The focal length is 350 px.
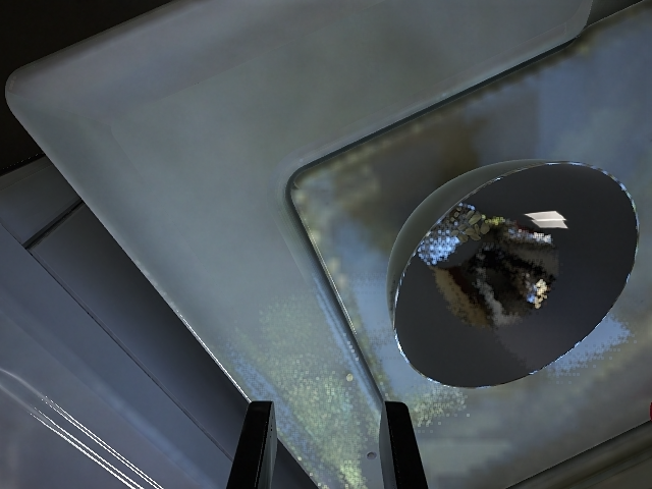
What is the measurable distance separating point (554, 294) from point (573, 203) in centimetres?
5.6

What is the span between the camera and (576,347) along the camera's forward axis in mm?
290

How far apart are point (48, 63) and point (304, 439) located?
28.0cm

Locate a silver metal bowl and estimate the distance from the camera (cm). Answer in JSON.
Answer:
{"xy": [483, 307], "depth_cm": 21.7}

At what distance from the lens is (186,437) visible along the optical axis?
270 millimetres

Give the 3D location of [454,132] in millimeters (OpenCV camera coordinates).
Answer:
(70, -60, 187)

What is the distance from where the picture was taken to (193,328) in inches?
8.00

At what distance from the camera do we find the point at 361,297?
22.4 cm

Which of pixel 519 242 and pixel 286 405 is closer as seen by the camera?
pixel 519 242

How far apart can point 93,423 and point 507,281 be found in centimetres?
27.4

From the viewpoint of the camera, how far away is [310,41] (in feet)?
0.504

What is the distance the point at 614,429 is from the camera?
1.254ft

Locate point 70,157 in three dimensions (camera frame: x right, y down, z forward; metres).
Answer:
(-0.111, -0.038, 0.151)

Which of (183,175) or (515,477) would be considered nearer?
(183,175)

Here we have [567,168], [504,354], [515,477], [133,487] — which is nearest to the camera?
[567,168]

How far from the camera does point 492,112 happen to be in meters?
0.186

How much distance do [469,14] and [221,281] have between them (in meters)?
0.184

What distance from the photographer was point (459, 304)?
8.62 inches
